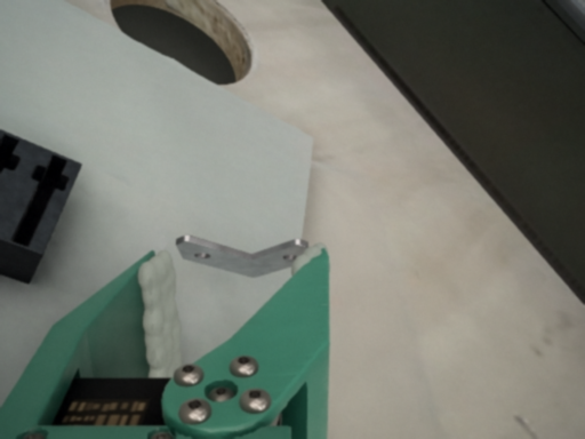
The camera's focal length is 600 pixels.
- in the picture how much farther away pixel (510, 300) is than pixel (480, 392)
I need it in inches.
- 2.3 inches
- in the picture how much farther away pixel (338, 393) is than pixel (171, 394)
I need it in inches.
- 5.2 inches
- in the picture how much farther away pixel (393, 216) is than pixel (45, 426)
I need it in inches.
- 9.0 inches
